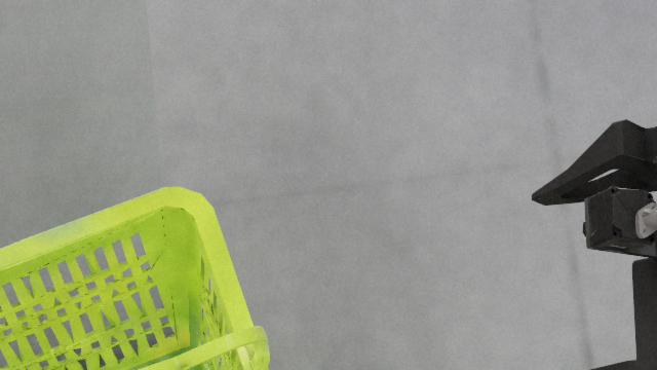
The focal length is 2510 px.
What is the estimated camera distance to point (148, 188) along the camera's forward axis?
69.75 inches

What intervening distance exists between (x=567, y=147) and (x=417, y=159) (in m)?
0.10

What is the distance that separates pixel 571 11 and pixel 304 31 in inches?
7.58

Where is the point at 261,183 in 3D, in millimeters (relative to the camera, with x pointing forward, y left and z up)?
(1768, 47, 1)

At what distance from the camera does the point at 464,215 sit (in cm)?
174.7

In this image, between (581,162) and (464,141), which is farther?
(464,141)

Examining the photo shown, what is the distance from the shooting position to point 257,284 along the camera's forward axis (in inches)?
68.38

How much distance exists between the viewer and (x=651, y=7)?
1802 millimetres

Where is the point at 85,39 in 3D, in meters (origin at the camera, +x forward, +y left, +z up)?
(1.823, 0.176, 0.105)

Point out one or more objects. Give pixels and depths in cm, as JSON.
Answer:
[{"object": "green basket", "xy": [182, 230], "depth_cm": 158.5}]

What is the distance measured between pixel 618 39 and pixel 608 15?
20 millimetres

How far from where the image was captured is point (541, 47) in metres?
1.79

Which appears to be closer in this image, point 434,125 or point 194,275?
point 194,275

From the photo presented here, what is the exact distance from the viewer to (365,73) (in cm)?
179.7

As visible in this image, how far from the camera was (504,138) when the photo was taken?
69.63 inches

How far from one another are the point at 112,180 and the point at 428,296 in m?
0.24

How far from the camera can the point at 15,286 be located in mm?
1579
